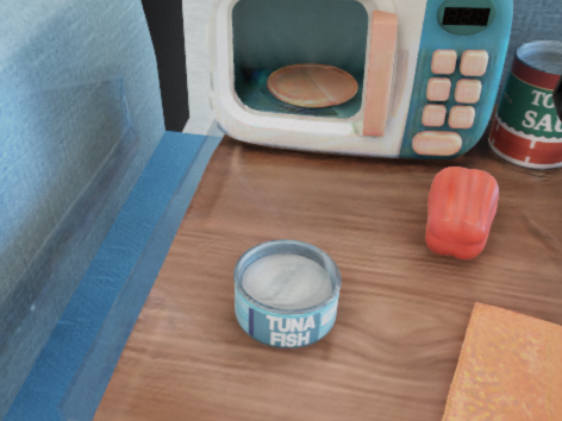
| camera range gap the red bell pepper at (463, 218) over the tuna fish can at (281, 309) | 66 mm |
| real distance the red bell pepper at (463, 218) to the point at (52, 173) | 393 mm |
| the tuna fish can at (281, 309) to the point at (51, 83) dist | 370 mm |
